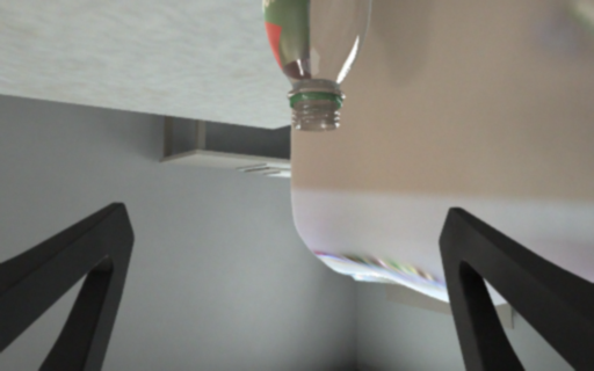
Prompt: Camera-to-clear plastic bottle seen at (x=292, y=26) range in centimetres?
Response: It's 21.4 cm away.

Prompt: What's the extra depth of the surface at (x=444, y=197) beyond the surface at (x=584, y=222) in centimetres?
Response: 3.4 cm farther.

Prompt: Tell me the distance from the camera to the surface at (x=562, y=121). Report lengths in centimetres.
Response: It's about 20.6 cm away.

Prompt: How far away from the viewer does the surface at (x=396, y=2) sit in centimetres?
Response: 26.6 cm, roughly.

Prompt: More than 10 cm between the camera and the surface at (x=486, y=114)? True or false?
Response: True.

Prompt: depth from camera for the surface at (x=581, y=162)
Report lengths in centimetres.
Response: The depth is 20.1 cm.

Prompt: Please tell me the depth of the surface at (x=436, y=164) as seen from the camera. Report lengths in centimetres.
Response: 23.8 cm or so.

